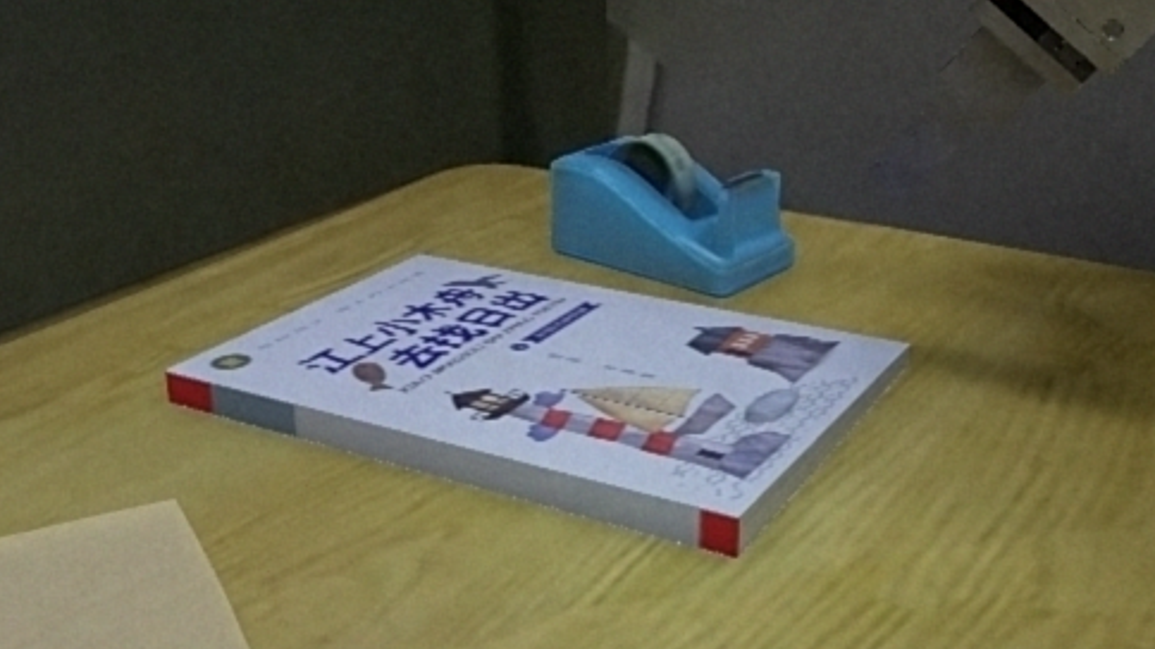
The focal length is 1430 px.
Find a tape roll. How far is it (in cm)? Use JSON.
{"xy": [647, 156], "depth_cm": 58.8}
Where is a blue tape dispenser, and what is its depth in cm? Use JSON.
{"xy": [643, 223], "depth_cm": 57.7}
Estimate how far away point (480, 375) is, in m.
0.474
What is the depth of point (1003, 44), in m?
0.419
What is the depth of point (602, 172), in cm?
58.7
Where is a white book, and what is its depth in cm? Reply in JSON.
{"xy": [602, 404], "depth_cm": 45.2}
